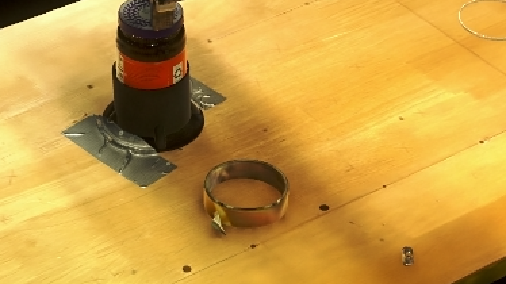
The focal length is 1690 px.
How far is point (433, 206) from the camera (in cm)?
163.9
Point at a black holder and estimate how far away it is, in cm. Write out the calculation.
Pixel: (165, 129)
Edge pixels: (107, 107), (196, 105)
Size in pixels = √((196 - 107)² + (107 - 105)²) = 89 px
Real size ≈ 9.5 cm
Distance = focal length · real size / size in pixels = 1690 · 9.5 / 89 = 180.4 cm
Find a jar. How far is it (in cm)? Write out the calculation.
Pixel: (133, 69)
Edge pixels: (116, 56), (186, 56)
Size in pixels = 186 - 116 = 70 px
Real size ≈ 7.0 cm
Distance = focal length · real size / size in pixels = 1690 · 7.0 / 70 = 169.0 cm
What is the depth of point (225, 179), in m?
1.665
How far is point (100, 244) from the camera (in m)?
1.591
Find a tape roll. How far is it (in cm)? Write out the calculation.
Pixel: (261, 219)
Edge pixels: (204, 203), (289, 184)
Size in pixels = √((289 - 204)² + (203 - 184)²) = 87 px
Real size ≈ 8.4 cm
Distance = focal length · real size / size in pixels = 1690 · 8.4 / 87 = 163.2 cm
